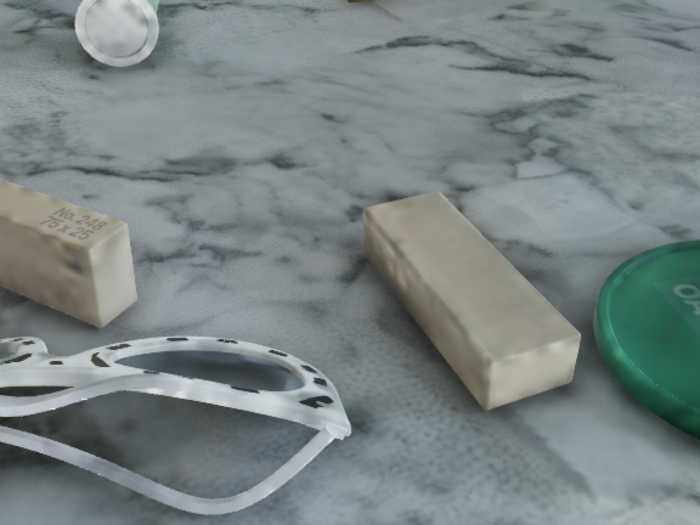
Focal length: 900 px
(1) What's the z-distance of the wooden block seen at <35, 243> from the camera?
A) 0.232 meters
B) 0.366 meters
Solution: A
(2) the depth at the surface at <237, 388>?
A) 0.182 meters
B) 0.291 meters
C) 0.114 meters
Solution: A
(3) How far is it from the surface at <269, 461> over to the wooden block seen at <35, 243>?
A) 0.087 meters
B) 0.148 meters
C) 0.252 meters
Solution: A
